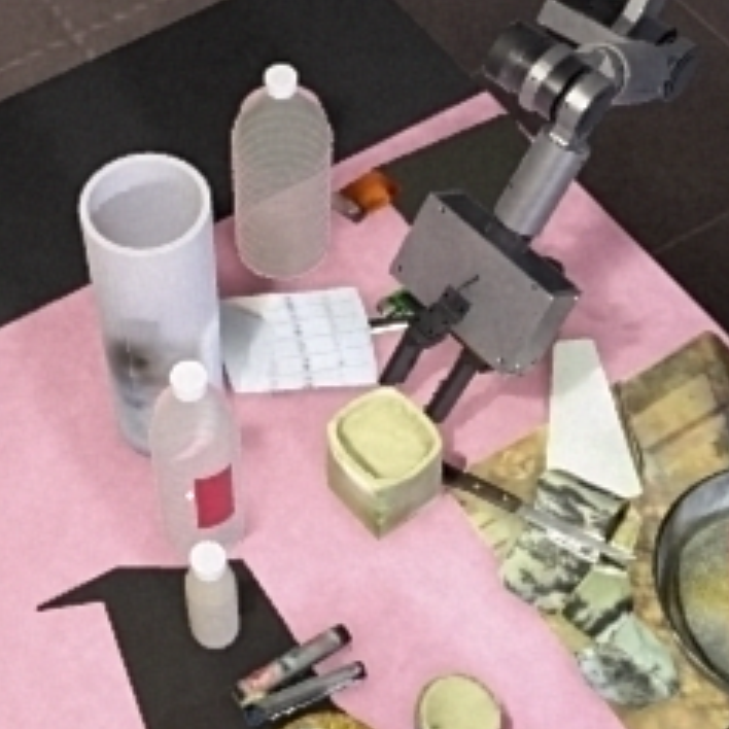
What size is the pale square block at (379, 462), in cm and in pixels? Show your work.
Physical size ≈ 10.4 cm
Edges: (338, 497), (428, 421)
Size in the image = √((428 − 338)² + (497 − 421)²) = 118 px
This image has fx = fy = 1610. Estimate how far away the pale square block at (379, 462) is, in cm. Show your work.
Distance from the camera = focal length × physical size ÷ size in the image = 1610 × 10.4 ÷ 118 = 141.9 cm
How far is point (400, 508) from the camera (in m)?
1.35
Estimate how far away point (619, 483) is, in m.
1.39
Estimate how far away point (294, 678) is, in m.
1.31
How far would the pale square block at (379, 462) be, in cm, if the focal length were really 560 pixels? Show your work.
Distance from the camera = focal length × physical size ÷ size in the image = 560 × 10.4 ÷ 118 = 49.4 cm
